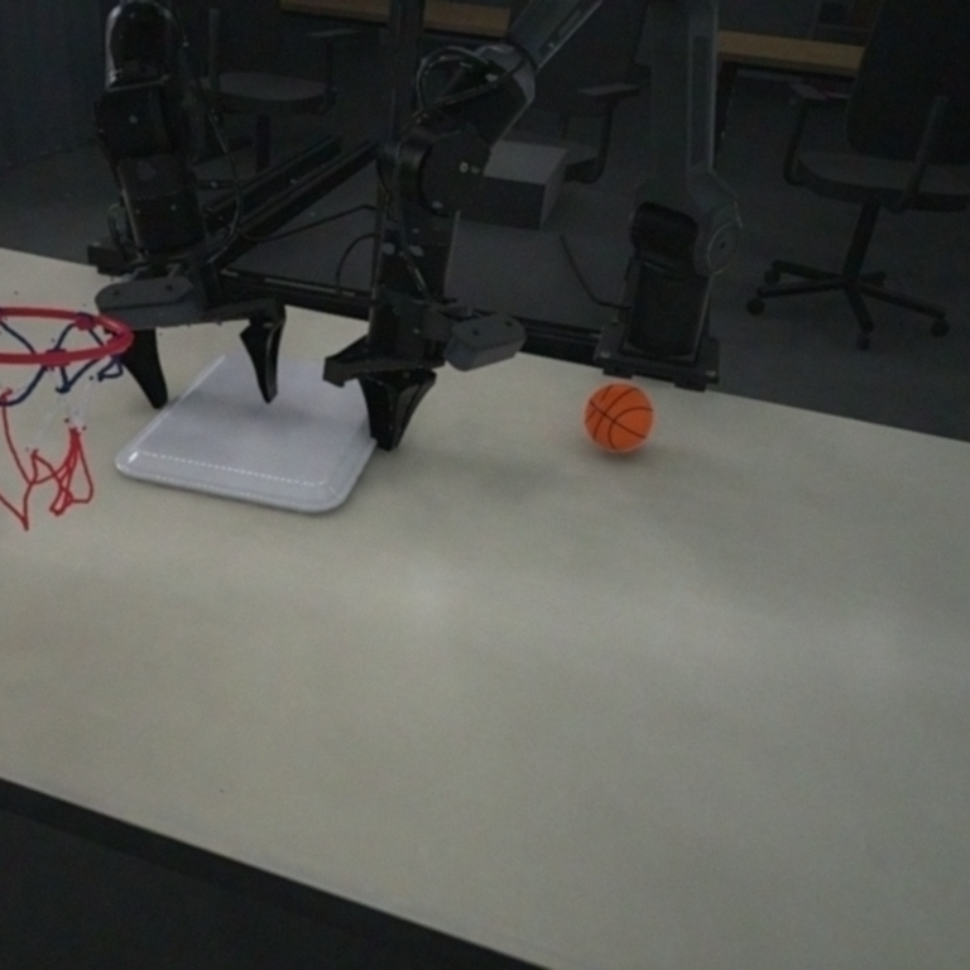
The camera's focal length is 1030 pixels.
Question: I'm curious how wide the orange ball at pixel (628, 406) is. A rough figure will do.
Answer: roughly 2 inches

